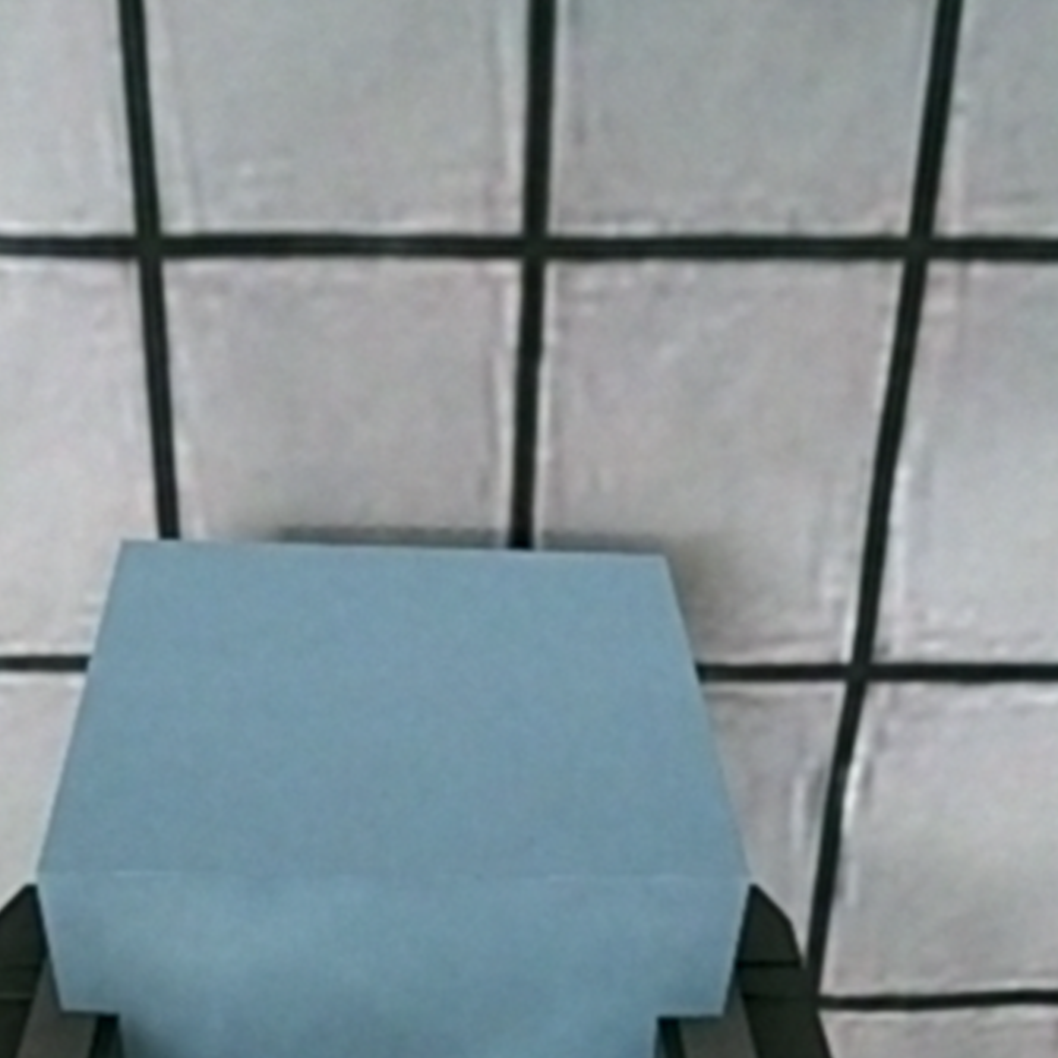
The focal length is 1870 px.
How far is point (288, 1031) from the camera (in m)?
0.140
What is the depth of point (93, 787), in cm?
14.1
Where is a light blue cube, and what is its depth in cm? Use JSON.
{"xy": [367, 1015], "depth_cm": 13.9}
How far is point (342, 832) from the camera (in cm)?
13.7
